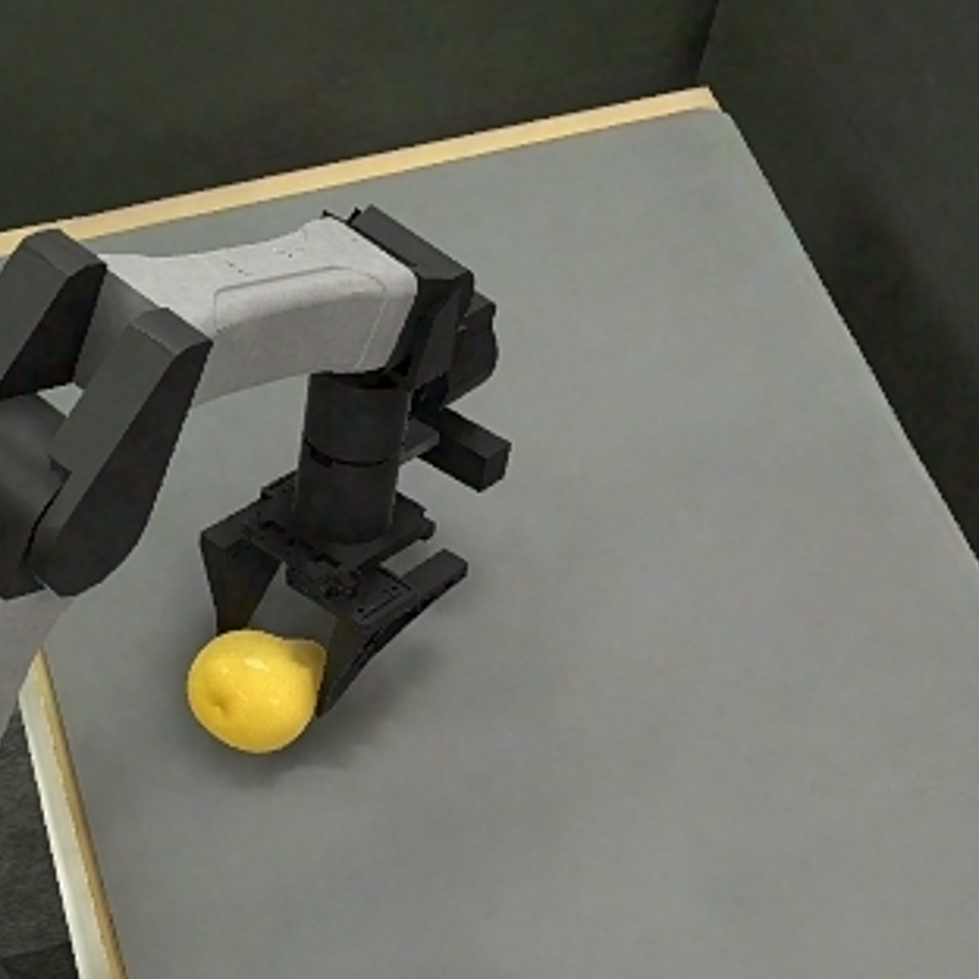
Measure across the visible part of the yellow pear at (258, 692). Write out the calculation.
Actual size ≈ 7.5 cm
Edges: (188, 679), (316, 703)
Apparent size = √((316 − 188)² + (703 − 679)²) = 130 px
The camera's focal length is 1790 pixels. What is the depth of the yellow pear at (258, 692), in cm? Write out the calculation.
Depth = focal length × actual size ÷ apparent size = 1790 × 7.5 ÷ 130 = 103.3 cm
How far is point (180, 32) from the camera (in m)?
1.588
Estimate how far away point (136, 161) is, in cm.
169.9
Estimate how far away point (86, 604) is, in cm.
111.9
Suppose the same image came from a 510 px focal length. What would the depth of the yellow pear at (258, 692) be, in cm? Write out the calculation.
Depth = focal length × actual size ÷ apparent size = 510 × 7.5 ÷ 130 = 29.4 cm
